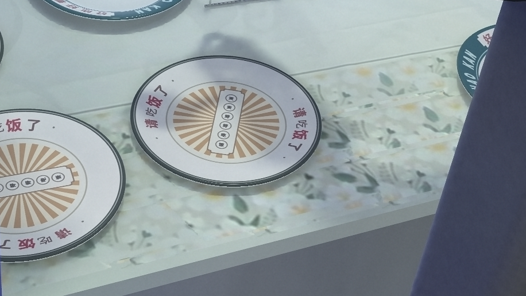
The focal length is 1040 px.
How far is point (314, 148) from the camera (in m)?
0.962
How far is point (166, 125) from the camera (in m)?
0.973
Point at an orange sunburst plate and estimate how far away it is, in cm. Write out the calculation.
Pixel: (182, 103)
Edge pixels: (130, 121), (321, 121)
Size in pixels = 321 - 130 = 191 px
Physical size ≈ 18.0 cm
Depth = focal length × physical size / size in pixels = 1040 × 18.0 / 191 = 98.0 cm
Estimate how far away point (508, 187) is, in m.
0.559
